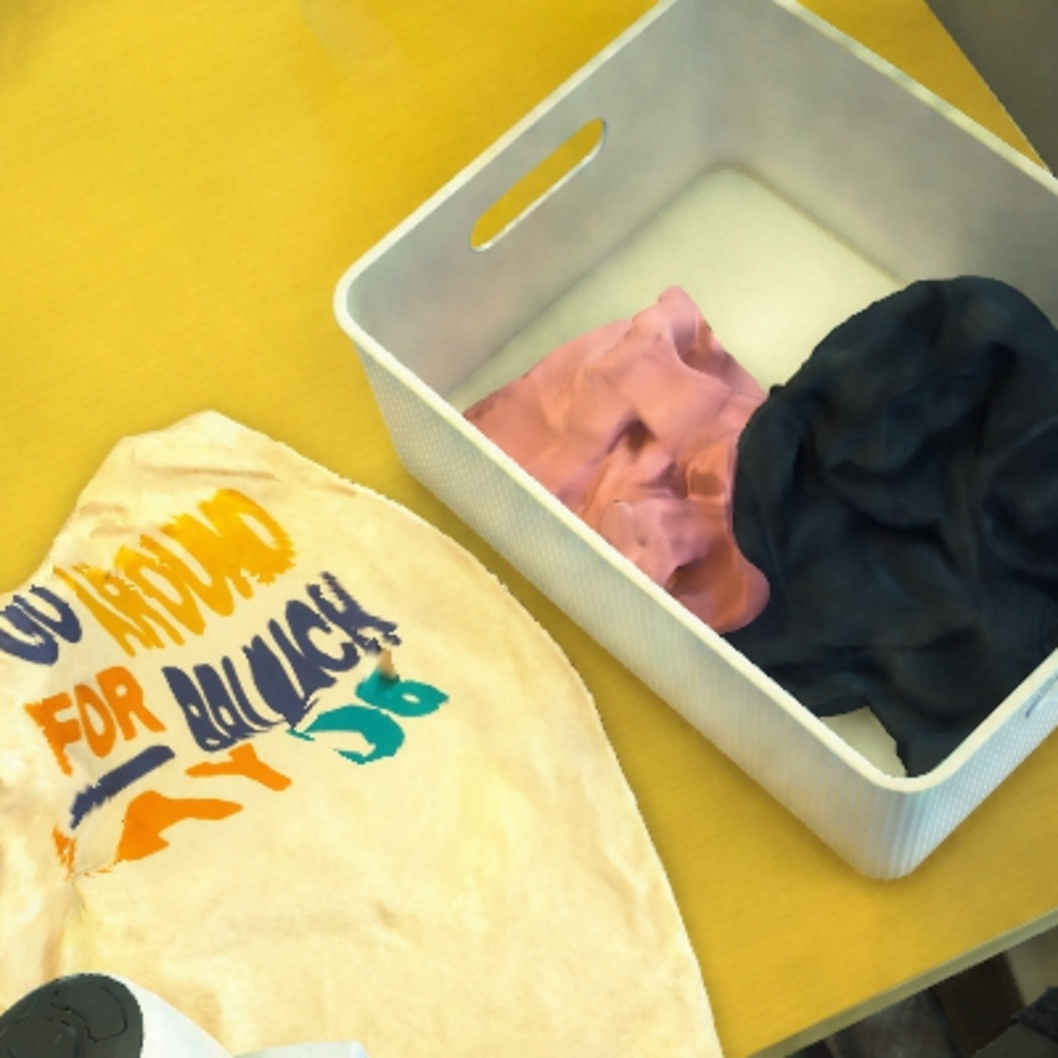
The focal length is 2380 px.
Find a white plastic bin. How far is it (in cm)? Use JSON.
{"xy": [678, 183], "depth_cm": 134.4}
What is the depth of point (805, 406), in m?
1.183
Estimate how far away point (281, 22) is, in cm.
145.2
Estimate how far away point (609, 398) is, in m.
1.218
